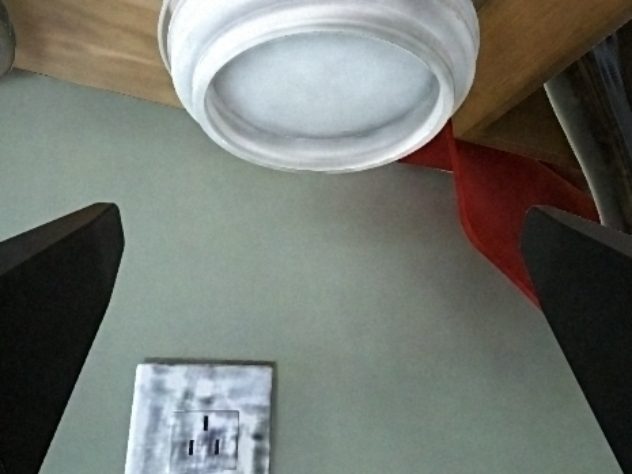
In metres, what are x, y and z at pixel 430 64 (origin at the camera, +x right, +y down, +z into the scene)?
(0.030, -0.045, 0.140)

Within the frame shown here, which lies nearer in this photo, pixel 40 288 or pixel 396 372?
pixel 40 288

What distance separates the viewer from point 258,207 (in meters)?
0.31

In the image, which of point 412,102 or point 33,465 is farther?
point 412,102

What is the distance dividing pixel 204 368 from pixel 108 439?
0.05 m

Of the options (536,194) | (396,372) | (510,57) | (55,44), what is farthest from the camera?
(396,372)

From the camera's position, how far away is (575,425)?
0.35 meters

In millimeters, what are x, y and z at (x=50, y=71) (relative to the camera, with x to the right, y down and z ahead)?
(-138, -86, 275)

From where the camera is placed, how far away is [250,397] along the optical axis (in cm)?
26.7

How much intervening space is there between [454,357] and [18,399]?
29.2 centimetres

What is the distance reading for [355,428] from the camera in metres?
0.29

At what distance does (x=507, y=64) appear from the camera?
8.54 inches

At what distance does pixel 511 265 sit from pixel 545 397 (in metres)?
0.17

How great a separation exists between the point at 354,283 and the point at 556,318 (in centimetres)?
22.0

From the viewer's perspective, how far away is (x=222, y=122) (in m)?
0.17

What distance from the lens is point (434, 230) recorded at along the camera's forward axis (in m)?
0.36

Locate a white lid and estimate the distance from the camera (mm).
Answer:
[386, 55], 155 mm

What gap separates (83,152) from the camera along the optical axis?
27.9cm
